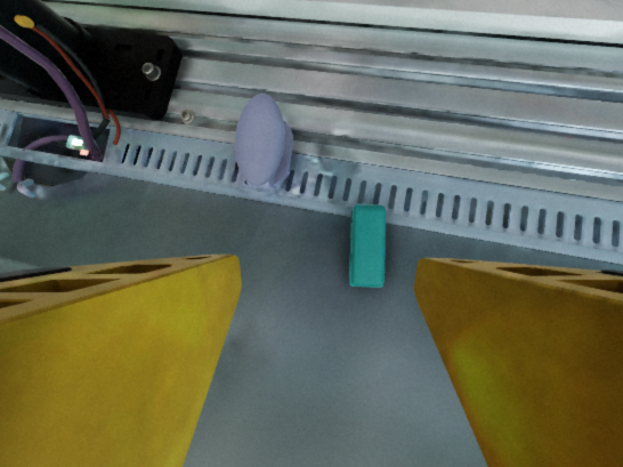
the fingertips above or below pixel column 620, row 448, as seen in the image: Above.
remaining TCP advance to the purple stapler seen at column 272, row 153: 80 mm.
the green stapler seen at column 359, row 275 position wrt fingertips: Right: 23 mm; down: 36 mm; forward: 54 mm.
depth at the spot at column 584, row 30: 168 mm.
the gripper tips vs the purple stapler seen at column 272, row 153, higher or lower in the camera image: Lower.
